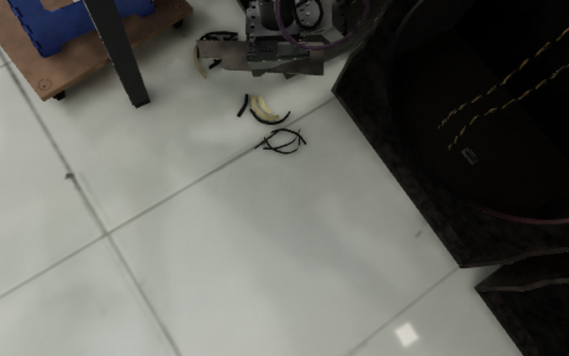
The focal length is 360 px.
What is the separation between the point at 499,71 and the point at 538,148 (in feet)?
0.707

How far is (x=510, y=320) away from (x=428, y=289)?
0.165 meters

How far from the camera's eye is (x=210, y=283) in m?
0.742

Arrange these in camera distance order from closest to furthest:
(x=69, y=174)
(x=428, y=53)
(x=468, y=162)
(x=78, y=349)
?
(x=78, y=349) < (x=69, y=174) < (x=468, y=162) < (x=428, y=53)

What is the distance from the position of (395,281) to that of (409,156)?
27.9cm

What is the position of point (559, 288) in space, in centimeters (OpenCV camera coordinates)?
(47.6, 19.5, 67.3)

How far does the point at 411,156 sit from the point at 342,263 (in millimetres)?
284

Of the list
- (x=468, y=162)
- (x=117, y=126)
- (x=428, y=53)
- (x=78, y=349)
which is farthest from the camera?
(x=428, y=53)

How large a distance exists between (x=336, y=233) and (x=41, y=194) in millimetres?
657

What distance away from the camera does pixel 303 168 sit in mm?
858

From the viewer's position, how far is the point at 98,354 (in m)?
0.663

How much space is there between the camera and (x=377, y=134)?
88.1cm

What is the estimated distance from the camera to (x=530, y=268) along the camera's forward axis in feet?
2.470

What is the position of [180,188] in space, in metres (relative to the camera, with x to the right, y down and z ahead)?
(-0.236, 0.024, 0.793)

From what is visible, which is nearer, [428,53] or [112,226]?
[112,226]

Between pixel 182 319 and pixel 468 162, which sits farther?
pixel 468 162

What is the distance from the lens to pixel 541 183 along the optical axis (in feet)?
2.996

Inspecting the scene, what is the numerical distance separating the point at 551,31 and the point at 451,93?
0.214 meters

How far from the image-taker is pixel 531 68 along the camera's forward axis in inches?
35.81

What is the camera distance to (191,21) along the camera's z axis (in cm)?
93.3

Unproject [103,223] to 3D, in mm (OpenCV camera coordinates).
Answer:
(-394, 98, 740)

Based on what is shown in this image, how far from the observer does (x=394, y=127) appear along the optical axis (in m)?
0.835

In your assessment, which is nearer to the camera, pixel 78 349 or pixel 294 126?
pixel 78 349
